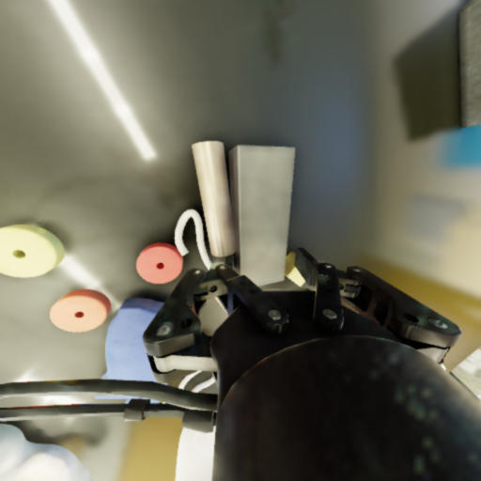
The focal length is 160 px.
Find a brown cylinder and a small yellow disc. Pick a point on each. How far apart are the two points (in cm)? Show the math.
Brown cylinder: at (211, 164), depth ≈ 11.5 cm
Small yellow disc: at (35, 249), depth ≈ 10.9 cm
Offset across the image ≈ 13.5 cm
Depth offset = 11.5 − 10.9 = 0.6 cm
Straight-line distance = √(offset across the image² + depth offset²) = √(13.5² + 0.6²) = 13.5 cm
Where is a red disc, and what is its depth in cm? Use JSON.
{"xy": [148, 262], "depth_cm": 13.6}
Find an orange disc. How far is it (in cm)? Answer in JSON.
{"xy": [65, 316], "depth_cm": 12.9}
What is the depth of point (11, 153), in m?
0.10
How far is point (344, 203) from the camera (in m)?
0.20
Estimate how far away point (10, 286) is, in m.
0.12
